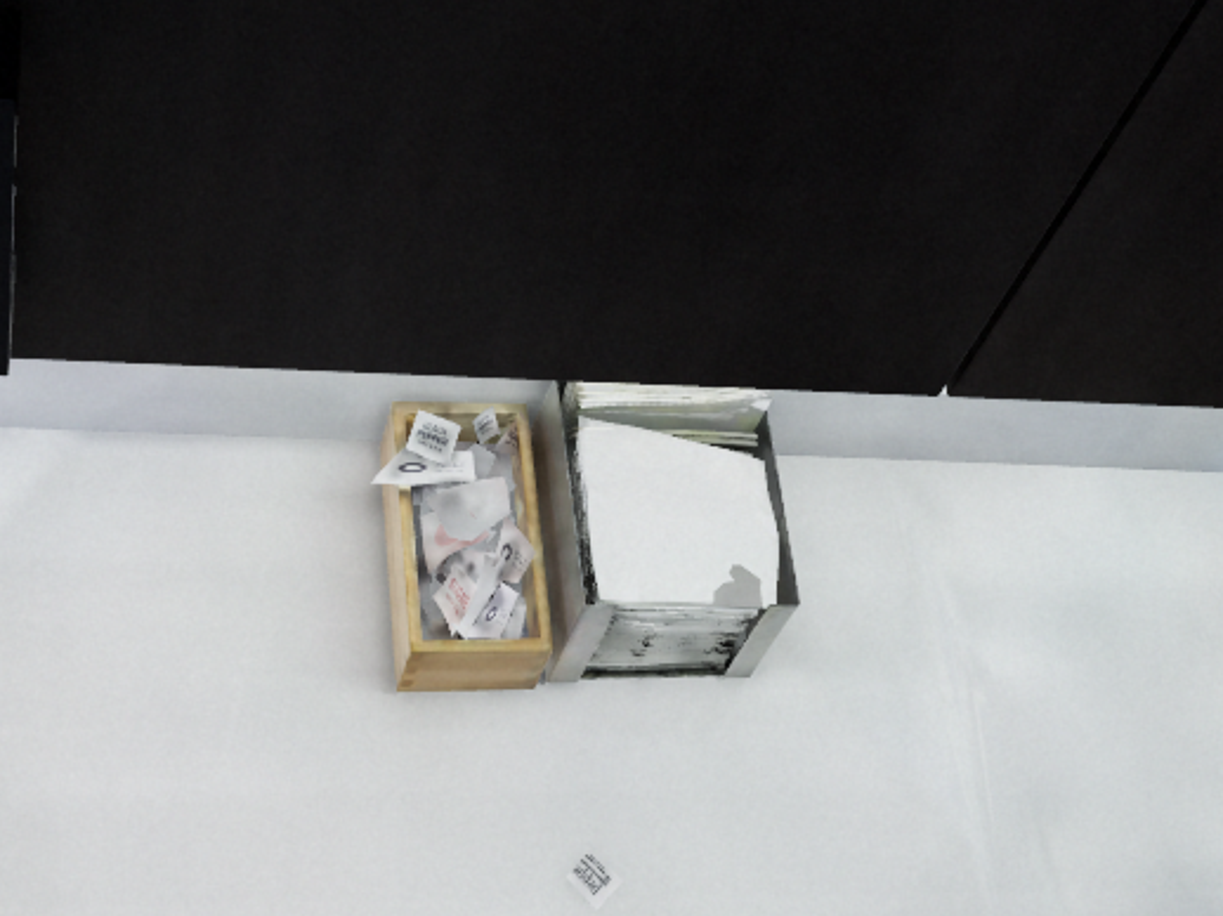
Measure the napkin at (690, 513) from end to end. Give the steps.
Actual size ≈ 12.1 cm
Endpoints: (588, 508), (773, 517)
Apparent size = √((773 − 588)² + (517 − 508)²) = 185 px
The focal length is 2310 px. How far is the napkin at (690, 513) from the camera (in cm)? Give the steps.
Distance = focal length × actual size ÷ apparent size = 2310 × 12.1 ÷ 185 = 151.1 cm
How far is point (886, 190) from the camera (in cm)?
80.3
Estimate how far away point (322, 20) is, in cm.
70.0
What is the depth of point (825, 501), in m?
1.611
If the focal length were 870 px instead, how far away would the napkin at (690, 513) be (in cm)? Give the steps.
Distance = focal length × actual size ÷ apparent size = 870 × 12.1 ÷ 185 = 56.9 cm
